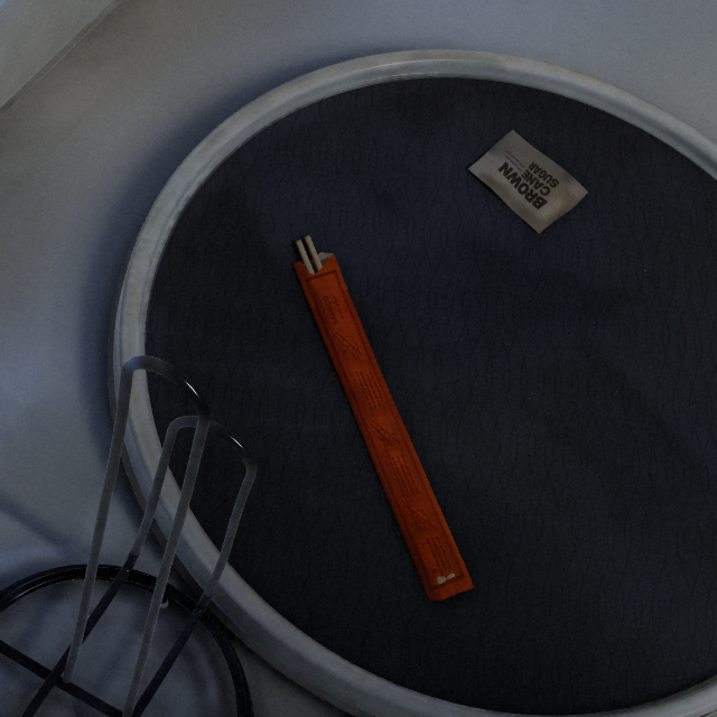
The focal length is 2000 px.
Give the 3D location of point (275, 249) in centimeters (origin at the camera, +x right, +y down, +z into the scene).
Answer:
(-4.9, -6.4, 116.4)

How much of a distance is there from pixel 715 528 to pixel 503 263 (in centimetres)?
20.1

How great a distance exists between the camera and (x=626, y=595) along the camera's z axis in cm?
109.5

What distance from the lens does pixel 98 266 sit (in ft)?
3.792

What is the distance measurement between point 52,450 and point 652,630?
341 mm

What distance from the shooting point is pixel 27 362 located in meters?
1.114

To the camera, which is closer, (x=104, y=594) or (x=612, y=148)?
(x=104, y=594)

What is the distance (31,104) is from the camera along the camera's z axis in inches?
47.42

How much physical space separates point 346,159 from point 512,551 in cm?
26.9

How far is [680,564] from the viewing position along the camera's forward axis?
3.650 ft

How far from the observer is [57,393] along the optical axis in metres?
1.108

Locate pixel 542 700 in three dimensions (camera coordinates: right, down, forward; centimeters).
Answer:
(9.7, 18.0, 105.2)

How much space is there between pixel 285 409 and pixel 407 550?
105mm

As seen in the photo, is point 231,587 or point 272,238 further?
point 272,238

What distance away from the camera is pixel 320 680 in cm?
103.3

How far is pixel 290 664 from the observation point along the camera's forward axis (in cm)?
103.8

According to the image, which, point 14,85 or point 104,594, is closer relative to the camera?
point 104,594
